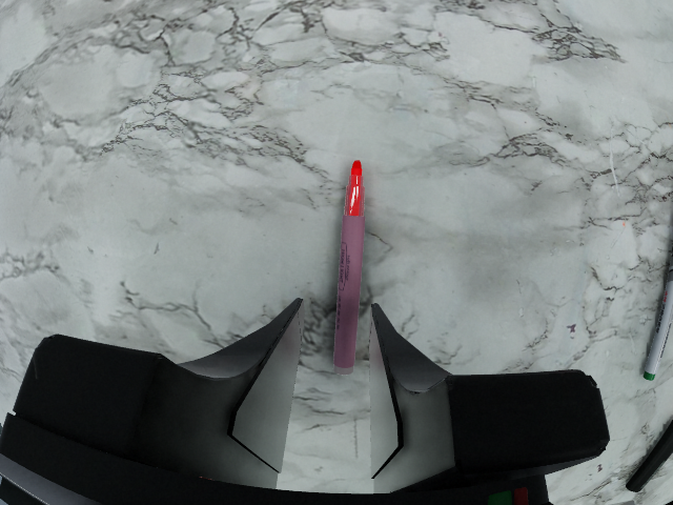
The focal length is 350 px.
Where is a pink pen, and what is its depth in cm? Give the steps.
Position in the image: (355, 190)
Edge pixels: (344, 375), (357, 159)
Size in the image = sqrt((357 - 344)**2 + (375 - 159)**2) = 216 px
Physical size ~ 10.4 cm
Depth = focal length * physical size / size in the image = 350 * 10.4 / 216 = 16.9 cm
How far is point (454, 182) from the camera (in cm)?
16.1
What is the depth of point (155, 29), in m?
0.161
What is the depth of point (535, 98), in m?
0.150
